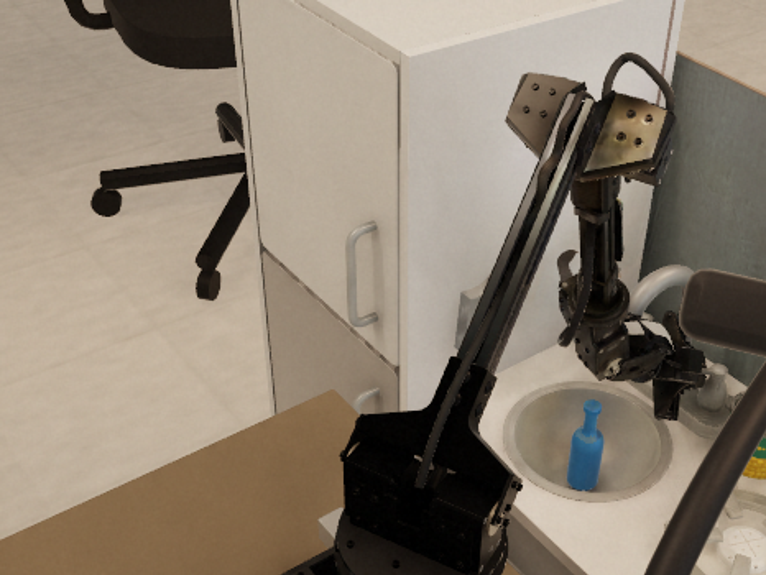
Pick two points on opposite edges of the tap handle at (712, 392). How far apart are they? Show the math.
Physical size ≈ 4.8 cm
Edge pixels: (712, 364), (712, 412)
Size in the image = 412 - 364 = 48 px
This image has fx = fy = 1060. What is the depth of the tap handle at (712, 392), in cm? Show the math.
Depth = focal length · physical size / size in the image = 1060 · 4.8 / 48 = 106.0 cm
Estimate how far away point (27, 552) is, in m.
0.75
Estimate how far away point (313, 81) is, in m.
0.94
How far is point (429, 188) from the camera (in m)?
0.89
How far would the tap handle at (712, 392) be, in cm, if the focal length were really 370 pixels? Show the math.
Depth = focal length · physical size / size in the image = 370 · 4.8 / 48 = 37.0 cm
